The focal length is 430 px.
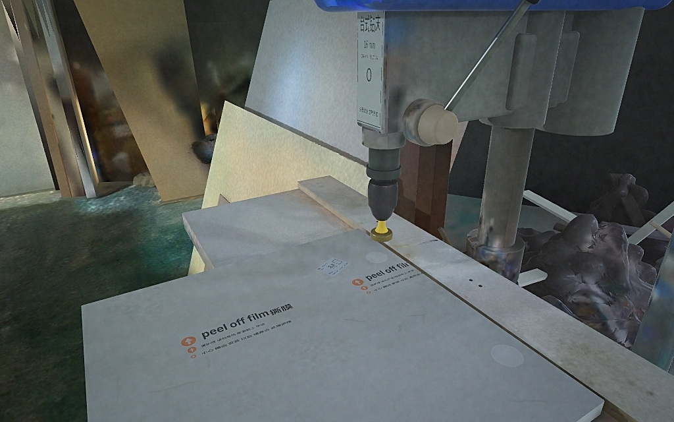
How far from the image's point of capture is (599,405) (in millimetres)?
417

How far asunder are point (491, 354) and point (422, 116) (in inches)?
11.49

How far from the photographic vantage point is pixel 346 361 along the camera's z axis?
0.473 metres

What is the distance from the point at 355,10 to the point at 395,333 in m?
0.382

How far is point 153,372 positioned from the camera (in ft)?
1.513

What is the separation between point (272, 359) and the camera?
476 millimetres

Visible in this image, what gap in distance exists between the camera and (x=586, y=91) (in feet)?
2.354

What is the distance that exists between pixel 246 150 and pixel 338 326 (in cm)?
130.8

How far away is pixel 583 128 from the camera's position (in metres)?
0.741

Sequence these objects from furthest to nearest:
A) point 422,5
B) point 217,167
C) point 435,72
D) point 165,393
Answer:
point 217,167
point 435,72
point 422,5
point 165,393

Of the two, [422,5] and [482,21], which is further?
[482,21]

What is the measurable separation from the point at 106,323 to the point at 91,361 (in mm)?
68

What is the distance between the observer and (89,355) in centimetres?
48.6

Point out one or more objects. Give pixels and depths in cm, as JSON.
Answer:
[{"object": "drill press handle", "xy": [440, 126], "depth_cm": 52.4}]

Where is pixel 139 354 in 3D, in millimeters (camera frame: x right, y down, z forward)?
(-225, 163, 486)

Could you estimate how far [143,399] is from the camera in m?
0.428

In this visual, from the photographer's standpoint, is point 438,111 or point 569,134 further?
point 569,134

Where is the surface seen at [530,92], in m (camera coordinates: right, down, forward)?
(0.295, -0.180, 0.652)
